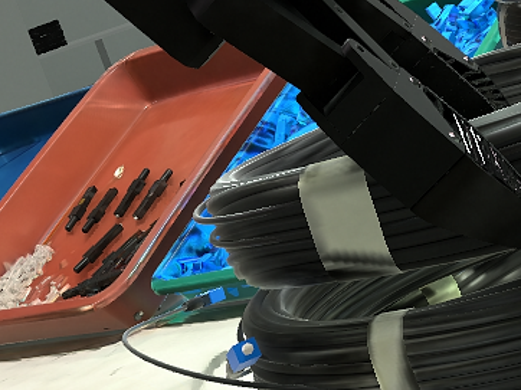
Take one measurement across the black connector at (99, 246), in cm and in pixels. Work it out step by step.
Physical size ≈ 5.6 cm
Edges: (74, 271), (122, 224)
Apparent size = √((122 − 74)² + (271 − 224)²) = 67 px
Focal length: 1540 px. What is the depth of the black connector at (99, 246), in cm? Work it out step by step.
Distance = focal length × physical size / apparent size = 1540 × 5.6 / 67 = 128.7 cm
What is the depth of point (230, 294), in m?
1.077
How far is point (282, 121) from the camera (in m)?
1.197
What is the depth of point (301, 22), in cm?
47.8
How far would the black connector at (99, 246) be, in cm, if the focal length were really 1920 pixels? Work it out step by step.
Distance = focal length × physical size / apparent size = 1920 × 5.6 / 67 = 160.5 cm
